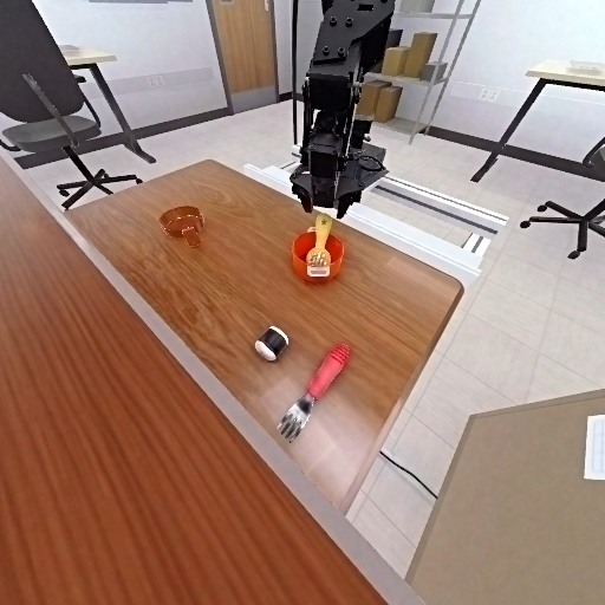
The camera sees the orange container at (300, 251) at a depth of 385 millimeters.
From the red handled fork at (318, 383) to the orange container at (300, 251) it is 235 millimeters.
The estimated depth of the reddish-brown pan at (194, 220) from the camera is 449 millimeters.
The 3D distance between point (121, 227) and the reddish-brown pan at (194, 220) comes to 148 millimeters.
